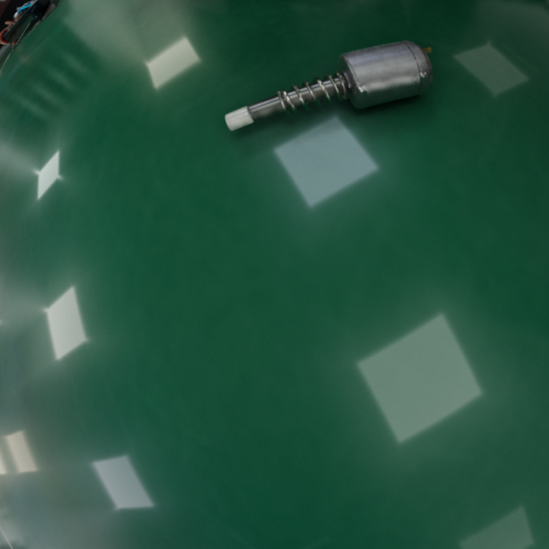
Say whether the surface at (526,356) is located less than 5 centimetres from the camera that shot this. No.
Looking at this photo, what's the depth of the grey metal cylinder at (384,77)? Reply in plain English. The distance from the camera to the grey metal cylinder at (384,77) is 8.2 centimetres.
Estimate the distance between the camera and the surface at (294,29). Reply in plain English. The surface at (294,29) lies at roughly 12.1 centimetres from the camera.
